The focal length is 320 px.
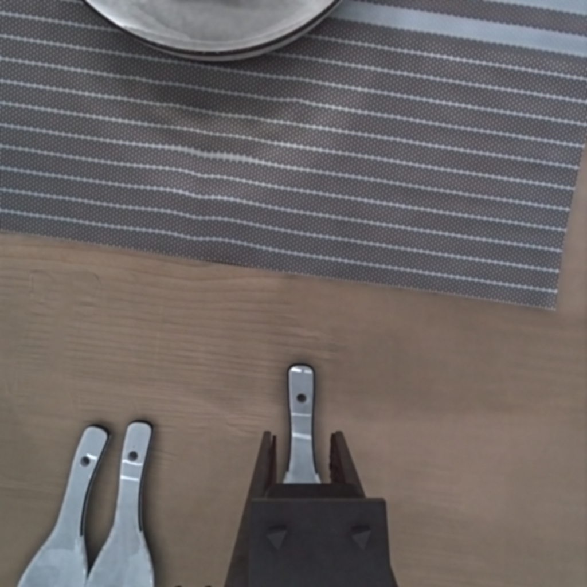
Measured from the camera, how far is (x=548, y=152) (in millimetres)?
191

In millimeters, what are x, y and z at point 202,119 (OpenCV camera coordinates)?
(-55, -105, 190)

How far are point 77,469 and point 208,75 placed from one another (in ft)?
0.831

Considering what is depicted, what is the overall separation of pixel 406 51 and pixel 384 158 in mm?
63

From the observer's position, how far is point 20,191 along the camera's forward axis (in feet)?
0.634

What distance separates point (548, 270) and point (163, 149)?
249mm

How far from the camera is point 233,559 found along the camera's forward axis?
0.096 meters

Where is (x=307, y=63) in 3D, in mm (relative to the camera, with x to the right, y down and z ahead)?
(8, -137, 187)

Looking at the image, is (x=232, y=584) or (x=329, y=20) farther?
(x=329, y=20)

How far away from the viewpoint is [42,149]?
19.1 centimetres

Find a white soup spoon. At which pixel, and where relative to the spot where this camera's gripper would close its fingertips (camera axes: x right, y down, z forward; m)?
(298, 384), offset (-0.002, -0.029, 0.028)

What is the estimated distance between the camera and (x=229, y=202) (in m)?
0.194

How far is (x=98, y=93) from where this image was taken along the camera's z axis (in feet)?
0.619

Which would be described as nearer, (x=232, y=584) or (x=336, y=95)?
(x=232, y=584)

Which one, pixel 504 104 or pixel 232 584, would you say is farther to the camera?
pixel 504 104

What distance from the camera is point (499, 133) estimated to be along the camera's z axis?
19.0 cm

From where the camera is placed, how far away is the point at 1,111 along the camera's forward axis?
190 mm

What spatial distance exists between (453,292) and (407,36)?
0.507ft
